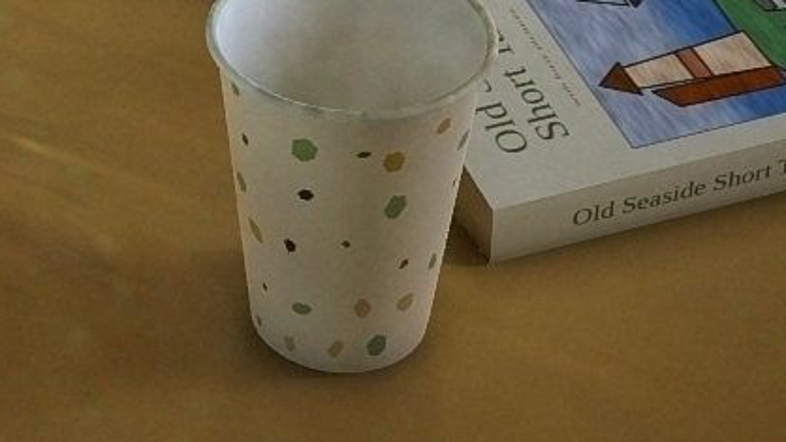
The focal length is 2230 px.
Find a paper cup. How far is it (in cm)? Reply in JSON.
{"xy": [322, 166], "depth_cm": 65.6}
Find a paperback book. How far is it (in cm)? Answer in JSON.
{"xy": [636, 111], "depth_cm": 78.3}
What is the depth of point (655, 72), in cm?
79.9
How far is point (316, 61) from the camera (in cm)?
72.7
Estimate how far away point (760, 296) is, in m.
0.741
